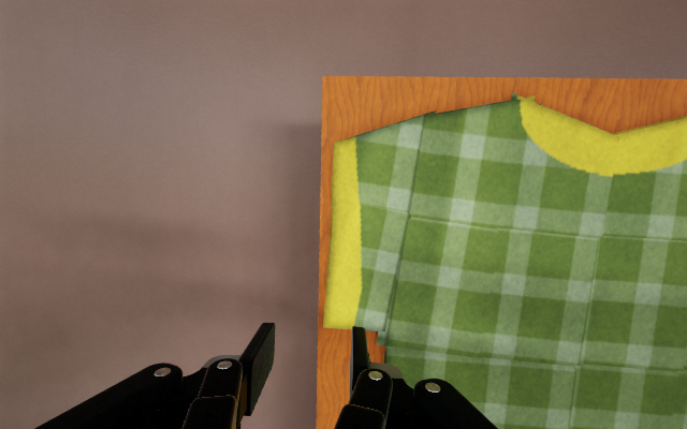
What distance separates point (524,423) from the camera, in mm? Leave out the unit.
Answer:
209
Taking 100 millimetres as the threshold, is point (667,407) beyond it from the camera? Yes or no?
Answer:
yes
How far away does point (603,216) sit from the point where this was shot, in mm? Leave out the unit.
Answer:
196
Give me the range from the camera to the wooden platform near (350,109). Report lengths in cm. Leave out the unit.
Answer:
20.2
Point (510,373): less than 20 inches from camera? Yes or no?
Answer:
yes
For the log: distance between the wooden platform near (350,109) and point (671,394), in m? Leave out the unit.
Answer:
0.274
